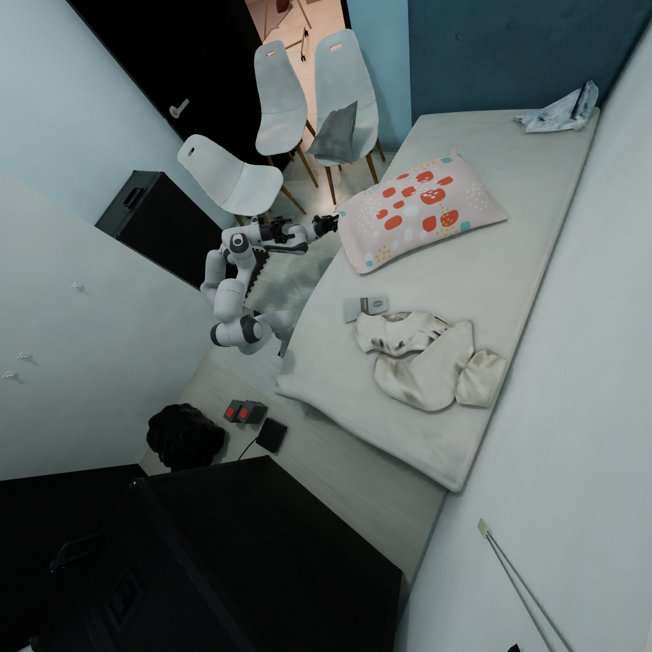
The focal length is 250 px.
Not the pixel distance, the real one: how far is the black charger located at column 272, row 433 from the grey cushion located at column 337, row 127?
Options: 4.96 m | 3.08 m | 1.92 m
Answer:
1.92 m
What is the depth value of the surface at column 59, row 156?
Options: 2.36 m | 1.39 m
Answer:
1.39 m
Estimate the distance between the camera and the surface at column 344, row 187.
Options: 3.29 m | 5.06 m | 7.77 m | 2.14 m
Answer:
2.14 m
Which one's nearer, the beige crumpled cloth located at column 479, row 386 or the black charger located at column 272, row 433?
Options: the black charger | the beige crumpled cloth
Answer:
the beige crumpled cloth
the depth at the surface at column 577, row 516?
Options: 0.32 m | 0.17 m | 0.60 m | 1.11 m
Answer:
0.32 m
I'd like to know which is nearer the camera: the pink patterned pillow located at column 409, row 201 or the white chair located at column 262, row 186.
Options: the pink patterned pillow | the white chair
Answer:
the pink patterned pillow
